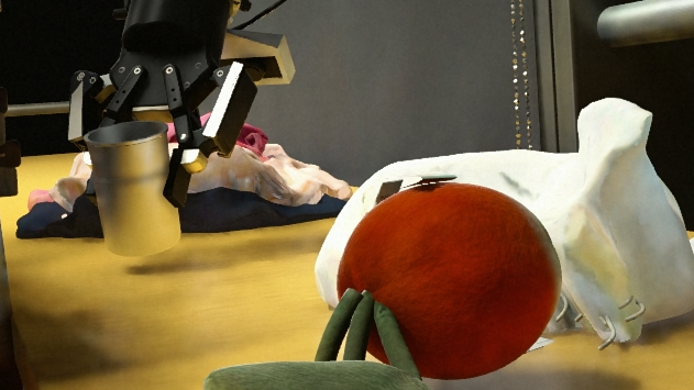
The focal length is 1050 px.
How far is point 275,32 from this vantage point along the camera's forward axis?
5.654 ft

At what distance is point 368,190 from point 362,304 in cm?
20.3

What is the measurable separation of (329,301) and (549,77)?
1.673 feet

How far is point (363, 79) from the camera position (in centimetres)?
139.5

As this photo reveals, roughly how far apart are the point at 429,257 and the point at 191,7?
469 mm

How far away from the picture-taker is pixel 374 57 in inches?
53.30

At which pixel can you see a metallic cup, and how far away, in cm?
(120, 177), 69.9 cm

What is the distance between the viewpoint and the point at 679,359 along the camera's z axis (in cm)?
40.0

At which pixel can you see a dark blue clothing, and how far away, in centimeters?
[231,213], 92.5 centimeters

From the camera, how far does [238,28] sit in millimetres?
873

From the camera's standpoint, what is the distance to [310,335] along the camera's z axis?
0.486 meters

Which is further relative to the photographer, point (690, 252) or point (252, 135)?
point (252, 135)

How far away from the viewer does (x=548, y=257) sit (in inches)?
14.04

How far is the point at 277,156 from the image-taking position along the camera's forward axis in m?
1.228

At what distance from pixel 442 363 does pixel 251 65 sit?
1.734 ft

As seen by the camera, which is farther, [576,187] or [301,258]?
[301,258]

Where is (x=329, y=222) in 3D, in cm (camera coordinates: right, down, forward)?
(-1.6, 2.5, 94.7)

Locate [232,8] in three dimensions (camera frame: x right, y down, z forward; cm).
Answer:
(-8.8, -14.3, 80.3)

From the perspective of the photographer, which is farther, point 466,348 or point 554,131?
point 554,131
